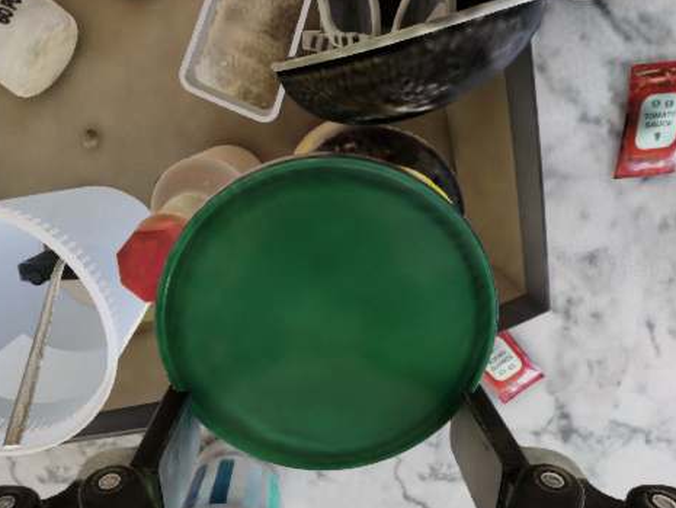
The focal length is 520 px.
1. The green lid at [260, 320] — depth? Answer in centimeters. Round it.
13
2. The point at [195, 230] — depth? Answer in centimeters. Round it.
12
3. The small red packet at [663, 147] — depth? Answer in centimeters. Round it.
34
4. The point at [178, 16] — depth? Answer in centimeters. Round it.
30
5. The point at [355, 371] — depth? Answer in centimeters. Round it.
14
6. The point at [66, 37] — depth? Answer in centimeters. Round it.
28
